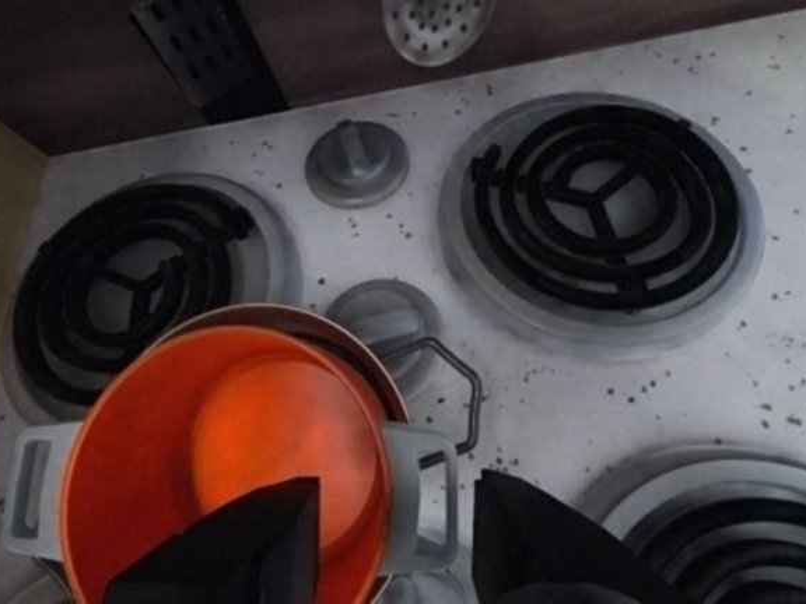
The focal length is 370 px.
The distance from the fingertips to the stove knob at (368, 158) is 0.153 metres.
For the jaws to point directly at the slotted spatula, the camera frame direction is up.
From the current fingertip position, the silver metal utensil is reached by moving 0.009 metres right, 0.177 metres up and 0.058 metres forward.
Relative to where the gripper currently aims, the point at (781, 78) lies 0.191 metres right and 0.179 metres up.
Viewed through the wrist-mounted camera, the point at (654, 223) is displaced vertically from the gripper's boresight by 0.092 metres up.
